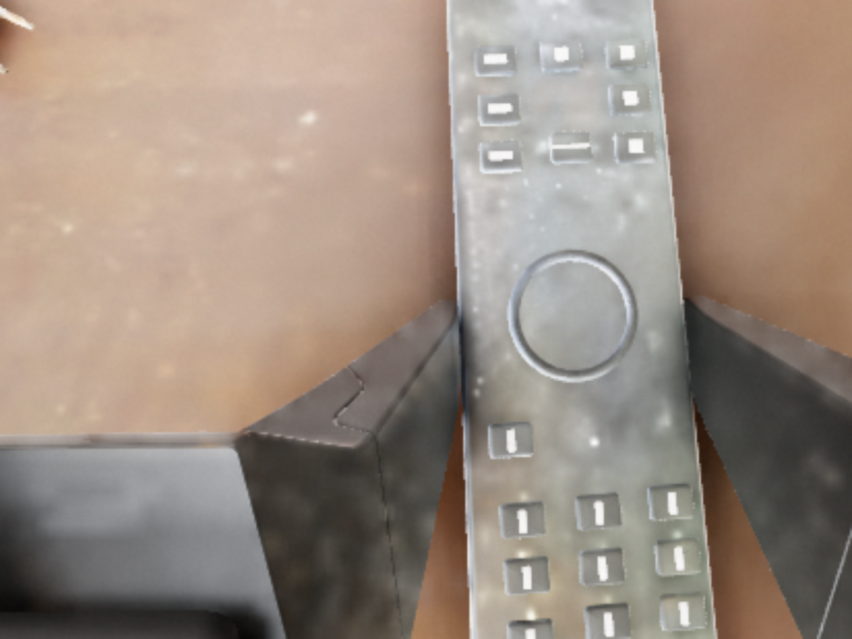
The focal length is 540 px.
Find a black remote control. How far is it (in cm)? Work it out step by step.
Location: (573, 371)
Opposite edges: (459, 327), (684, 318)
Apparent size = √((684 − 459)² + (327 − 318)²) = 225 px
True size ≈ 4.1 cm
Distance from the camera = focal length × true size / apparent size = 540 × 4.1 / 225 = 9.8 cm
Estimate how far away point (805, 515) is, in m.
0.069
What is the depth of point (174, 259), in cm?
12.3
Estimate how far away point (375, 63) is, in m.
0.129
